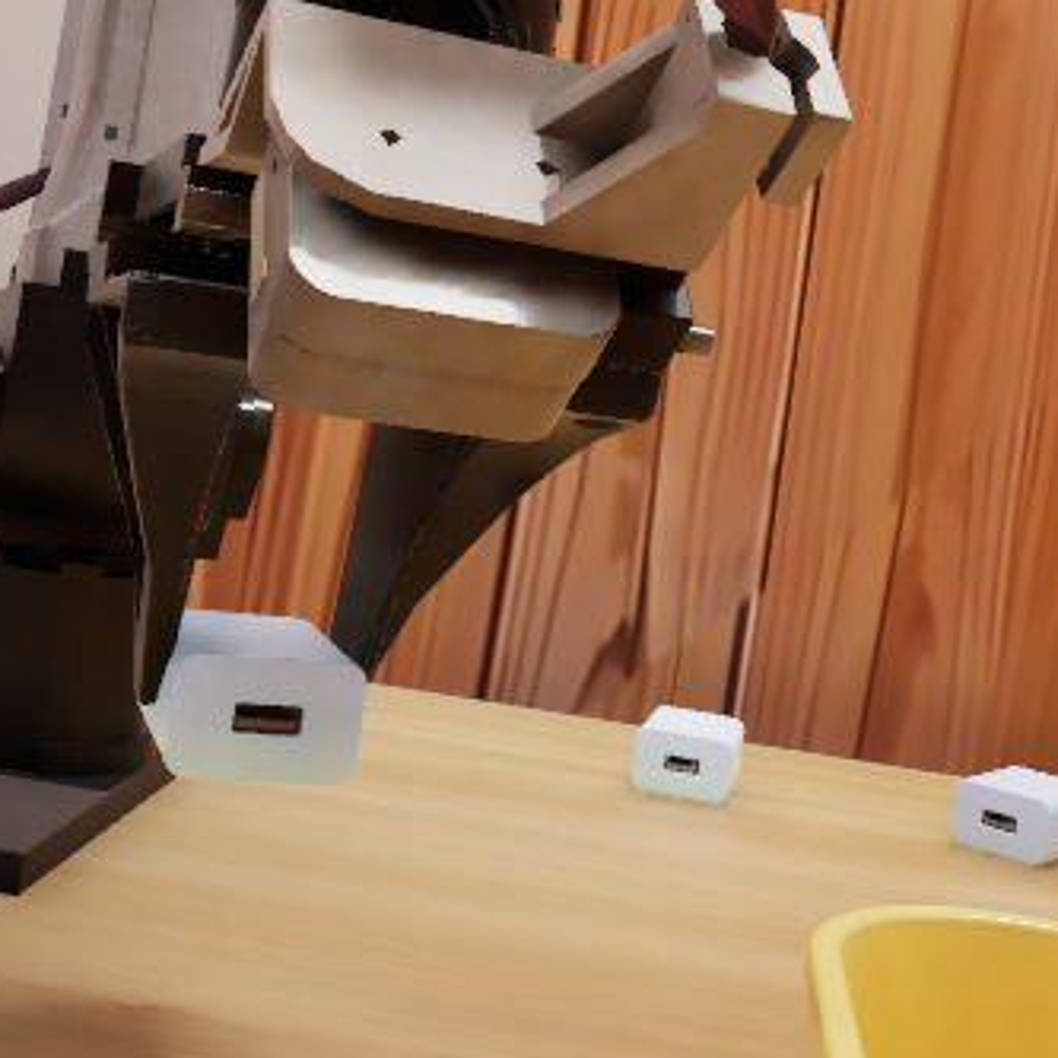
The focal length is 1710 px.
the white plug located at (x=271, y=722) width:
38 mm.
